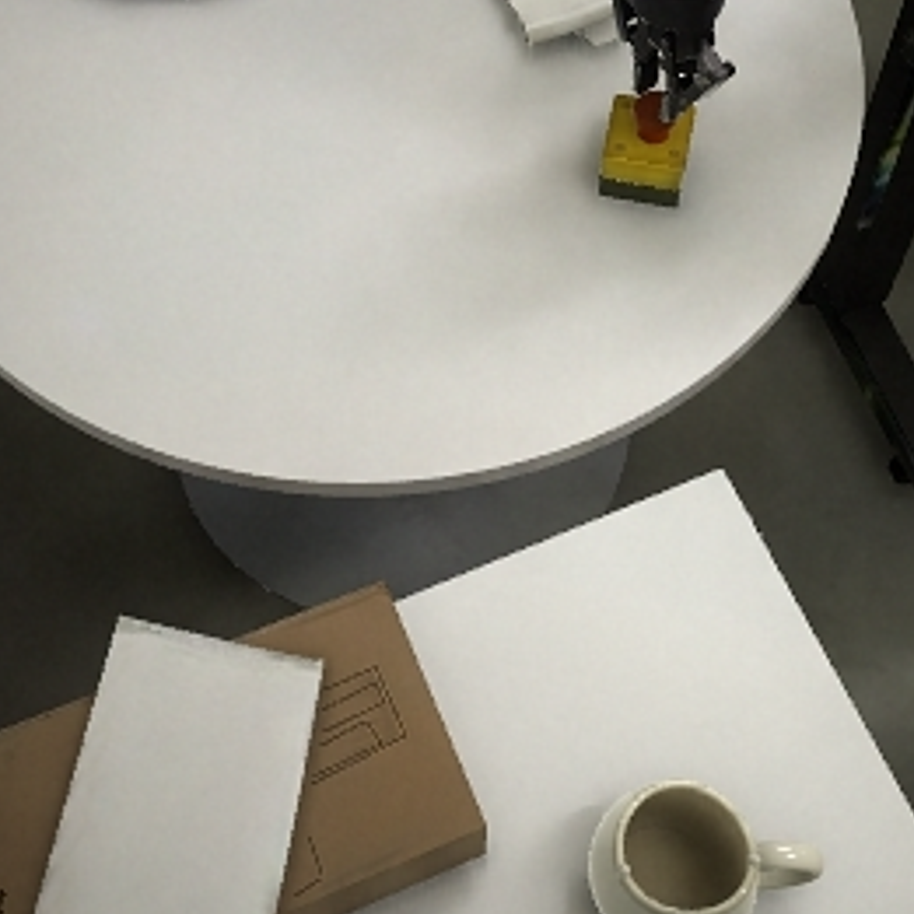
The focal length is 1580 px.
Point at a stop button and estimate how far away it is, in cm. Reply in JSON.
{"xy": [656, 152], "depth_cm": 134.5}
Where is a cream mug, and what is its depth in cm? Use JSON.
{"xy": [681, 838], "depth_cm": 109.4}
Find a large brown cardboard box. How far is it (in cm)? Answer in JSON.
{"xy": [372, 747], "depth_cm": 104.4}
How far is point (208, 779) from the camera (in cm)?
101.0
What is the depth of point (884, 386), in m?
2.036
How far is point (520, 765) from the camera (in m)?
1.123
